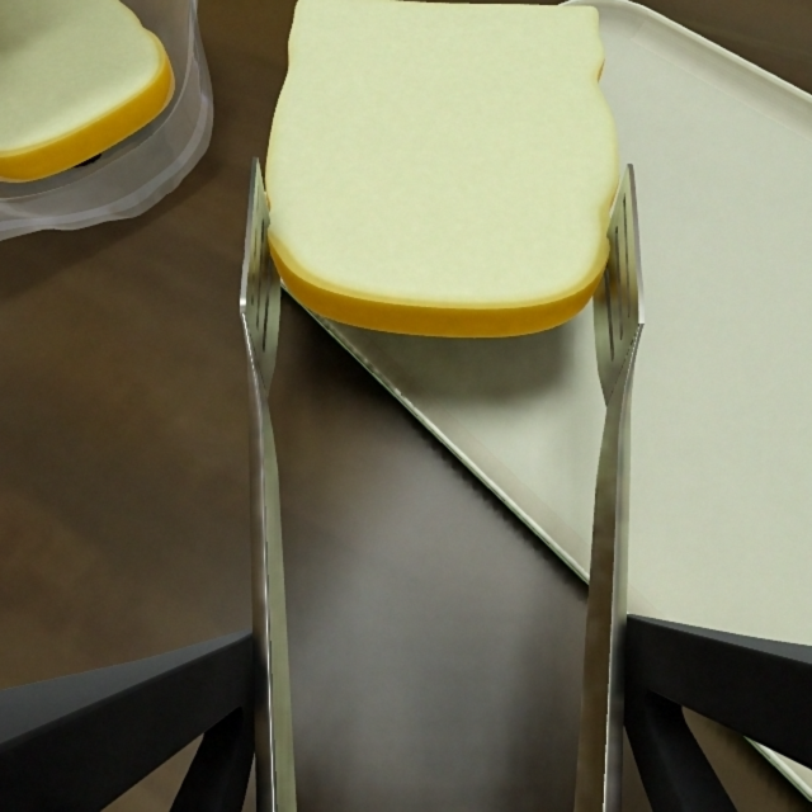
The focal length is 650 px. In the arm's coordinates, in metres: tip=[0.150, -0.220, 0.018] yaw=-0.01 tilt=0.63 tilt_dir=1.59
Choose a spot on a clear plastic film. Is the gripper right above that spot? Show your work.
Clear plastic film: at (149, 187)
Where the gripper would land: (433, 689)
Offset right in the image ≈ -0.112 m
Offset up in the image ≈ 0.188 m
Image right, in the arm's axes = (cos(yaw), sin(yaw)) = (cos(-0.01), sin(-0.01)) = (1.000, -0.010)
Image up, in the arm's axes = (-sin(yaw), cos(yaw)) = (0.010, 1.000)
Move = offset right × image right + offset up × image up = -0.112 × (1.000, -0.010) + 0.188 × (0.010, 1.000) = (-0.110, 0.189) m
Target = tip + move = (0.150, -0.220) + (-0.110, 0.189) = (0.040, -0.031) m
Distance to move = √((-0.110)² + 0.189²) = 0.219 m
Lined up (within 0.02 m)? 0.219 ≥ 0.02, so no
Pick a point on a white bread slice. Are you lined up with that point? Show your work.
White bread slice: at (440, 144)
Where the gripper would land: (433, 689)
Offset right in the image ≈ 0.004 m
Offset up in the image ≈ 0.150 m
Image right, in the arm's axes = (cos(yaw), sin(yaw)) = (cos(-0.01), sin(-0.01)) = (1.000, -0.010)
Image up, in the arm's axes = (-sin(yaw), cos(yaw)) = (0.010, 1.000)
Move = offset right × image right + offset up × image up = 0.004 × (1.000, -0.010) + 0.150 × (0.010, 1.000) = (0.005, 0.150) m
Target = tip + move = (0.150, -0.220) + (0.005, 0.150) = (0.155, -0.070) m
Distance to move = √(0.005² + 0.150²) = 0.150 m
Lined up (within 0.02 m)? 0.150 ≥ 0.02, so no
